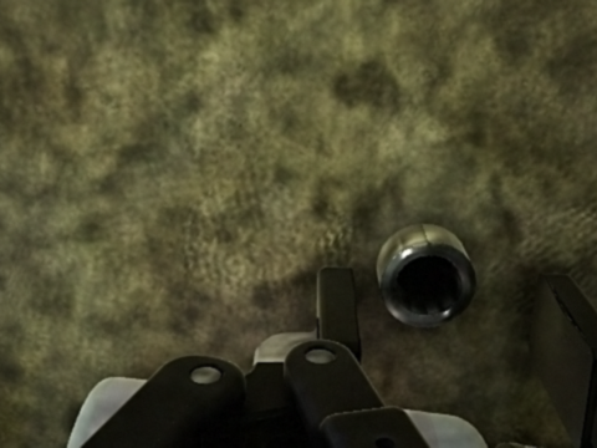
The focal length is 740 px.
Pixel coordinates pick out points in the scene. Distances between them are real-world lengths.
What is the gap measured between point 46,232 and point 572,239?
11.6 cm

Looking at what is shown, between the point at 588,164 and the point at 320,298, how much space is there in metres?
0.064

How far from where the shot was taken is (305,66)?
15.0 centimetres

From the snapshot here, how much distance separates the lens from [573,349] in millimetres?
139

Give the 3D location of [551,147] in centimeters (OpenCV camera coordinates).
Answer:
(5.3, -1.6, 15.5)

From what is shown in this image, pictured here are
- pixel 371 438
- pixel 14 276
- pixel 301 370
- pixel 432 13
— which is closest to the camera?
pixel 371 438

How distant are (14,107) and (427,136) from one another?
86 millimetres

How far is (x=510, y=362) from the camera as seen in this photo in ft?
0.569

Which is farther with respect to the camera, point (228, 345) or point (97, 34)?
point (228, 345)

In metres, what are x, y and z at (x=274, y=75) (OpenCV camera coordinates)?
(-0.005, -0.030, 0.151)

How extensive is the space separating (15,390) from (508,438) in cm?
12.0

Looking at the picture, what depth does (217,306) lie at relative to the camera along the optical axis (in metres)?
0.170

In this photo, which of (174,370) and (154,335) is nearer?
(174,370)

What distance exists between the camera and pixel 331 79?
0.495 ft

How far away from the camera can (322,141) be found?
156mm

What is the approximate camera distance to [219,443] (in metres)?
0.114

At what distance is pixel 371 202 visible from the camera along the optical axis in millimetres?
160
